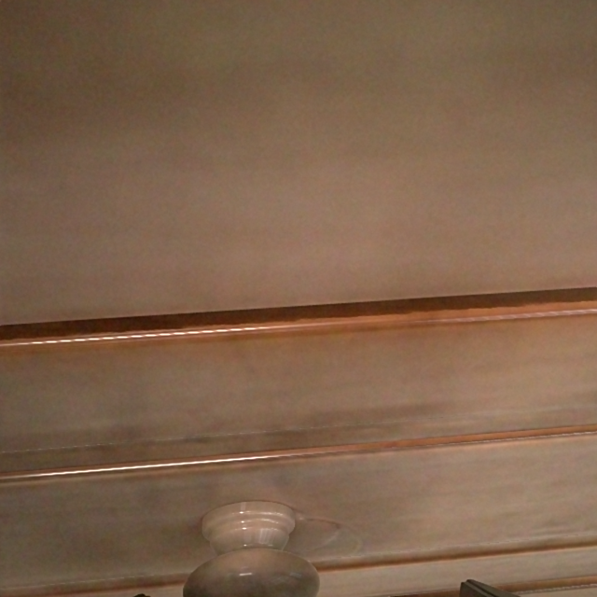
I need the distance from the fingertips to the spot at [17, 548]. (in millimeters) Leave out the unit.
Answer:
66
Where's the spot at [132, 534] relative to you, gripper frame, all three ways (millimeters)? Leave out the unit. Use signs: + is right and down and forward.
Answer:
[-38, -16, +6]
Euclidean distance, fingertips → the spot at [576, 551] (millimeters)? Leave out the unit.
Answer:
90
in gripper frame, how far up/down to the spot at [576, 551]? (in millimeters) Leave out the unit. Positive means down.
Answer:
+24
